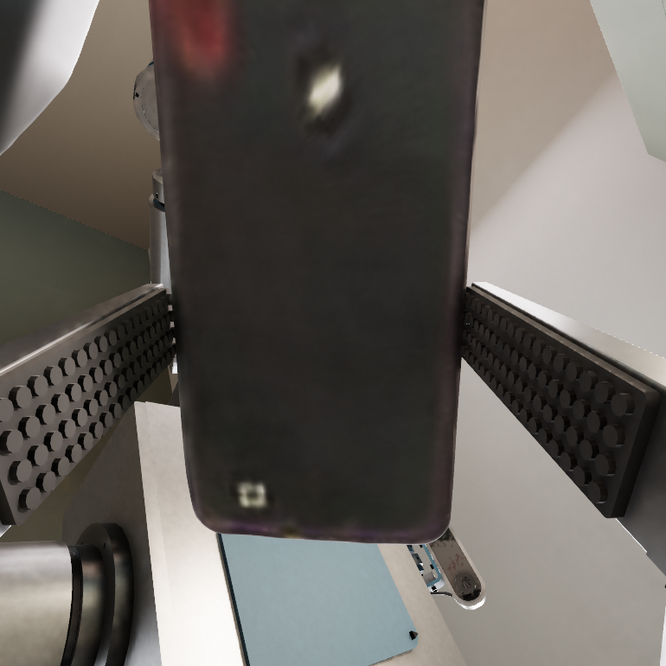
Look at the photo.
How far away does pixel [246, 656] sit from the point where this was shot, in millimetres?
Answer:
247mm.
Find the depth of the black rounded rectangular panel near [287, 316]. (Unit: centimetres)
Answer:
11.9cm.
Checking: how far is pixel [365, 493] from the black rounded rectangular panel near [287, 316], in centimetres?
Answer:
5.9cm.
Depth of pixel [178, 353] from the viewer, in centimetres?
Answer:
12.0cm.
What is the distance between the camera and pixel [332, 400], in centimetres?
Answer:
12.3cm.
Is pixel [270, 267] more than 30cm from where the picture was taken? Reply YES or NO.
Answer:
NO.
